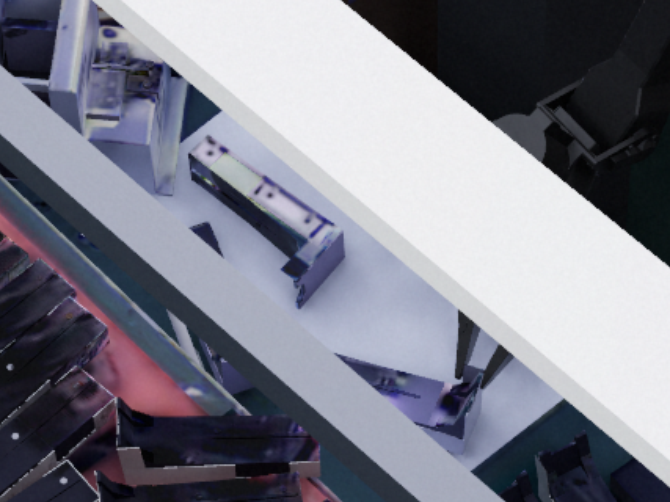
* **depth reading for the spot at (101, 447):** 300 centimeters
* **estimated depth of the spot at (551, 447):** 312 centimeters
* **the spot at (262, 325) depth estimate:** 181 centimeters
